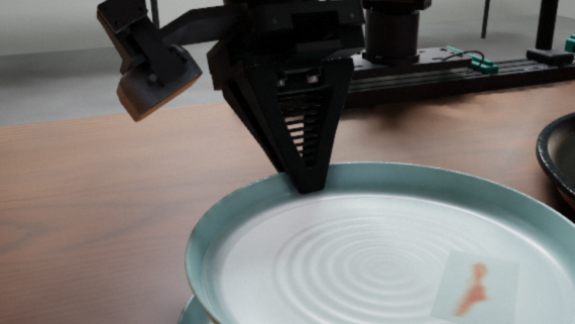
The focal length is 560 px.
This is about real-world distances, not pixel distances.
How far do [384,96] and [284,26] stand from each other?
40.8cm

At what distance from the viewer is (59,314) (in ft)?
1.086

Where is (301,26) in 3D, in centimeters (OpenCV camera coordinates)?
(0.8, -7.6, 31.5)

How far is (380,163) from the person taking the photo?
0.340m

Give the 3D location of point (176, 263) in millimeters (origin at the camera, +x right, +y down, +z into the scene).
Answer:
(-74, 67, 376)

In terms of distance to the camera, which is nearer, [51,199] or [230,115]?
[51,199]

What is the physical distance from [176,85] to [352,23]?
0.327ft

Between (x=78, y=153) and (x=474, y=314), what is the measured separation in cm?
42.7

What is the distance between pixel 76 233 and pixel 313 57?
0.742 ft

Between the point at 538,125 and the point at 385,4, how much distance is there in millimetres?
218

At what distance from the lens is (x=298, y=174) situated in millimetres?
323

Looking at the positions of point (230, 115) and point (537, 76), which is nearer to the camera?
point (230, 115)

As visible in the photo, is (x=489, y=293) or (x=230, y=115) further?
(x=230, y=115)

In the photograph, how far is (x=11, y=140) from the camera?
22.85 inches

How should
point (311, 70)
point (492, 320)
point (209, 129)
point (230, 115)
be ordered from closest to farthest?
point (492, 320), point (311, 70), point (209, 129), point (230, 115)

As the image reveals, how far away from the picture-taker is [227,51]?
1.053 feet

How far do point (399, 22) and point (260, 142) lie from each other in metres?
0.370

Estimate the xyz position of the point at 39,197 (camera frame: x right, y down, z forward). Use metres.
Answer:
(-0.203, 0.029, 0.465)

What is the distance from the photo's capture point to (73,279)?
0.362m

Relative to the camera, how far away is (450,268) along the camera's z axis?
262mm

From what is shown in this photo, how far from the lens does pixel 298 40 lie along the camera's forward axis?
33.1cm

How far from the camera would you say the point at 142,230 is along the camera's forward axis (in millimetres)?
415

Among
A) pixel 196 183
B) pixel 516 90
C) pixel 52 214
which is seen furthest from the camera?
pixel 516 90
